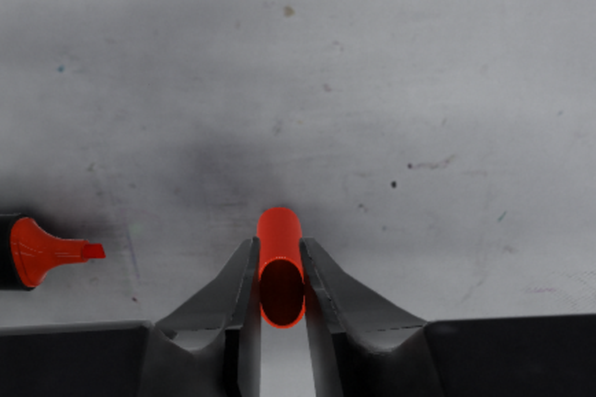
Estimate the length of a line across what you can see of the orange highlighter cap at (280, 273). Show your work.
True size: about 3.9 cm
Edge pixels: (278, 207), (283, 328)
Size in the image = sqrt((283 - 278)^2 + (328 - 207)^2) = 121 px
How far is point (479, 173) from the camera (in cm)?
16.0
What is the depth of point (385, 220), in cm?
16.8
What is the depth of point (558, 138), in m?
0.155
